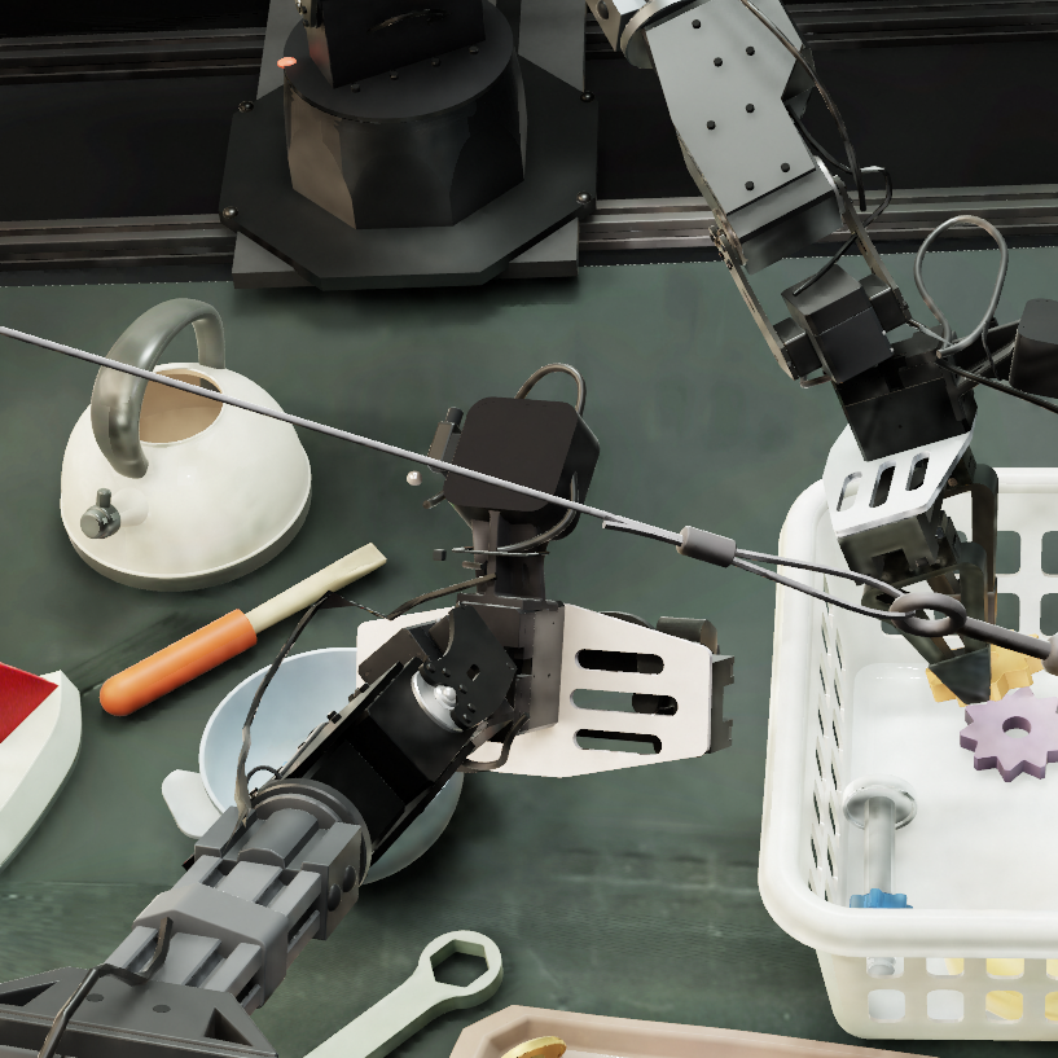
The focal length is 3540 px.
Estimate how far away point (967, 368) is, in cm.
148.2
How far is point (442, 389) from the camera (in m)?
1.853
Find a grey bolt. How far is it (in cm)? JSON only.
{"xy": [894, 802], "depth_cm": 160.9}
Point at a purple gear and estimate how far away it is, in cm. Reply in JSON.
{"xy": [1052, 724], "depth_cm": 165.4}
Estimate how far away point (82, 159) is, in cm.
200.1
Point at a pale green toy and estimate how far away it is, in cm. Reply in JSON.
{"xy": [385, 1018], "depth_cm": 154.5}
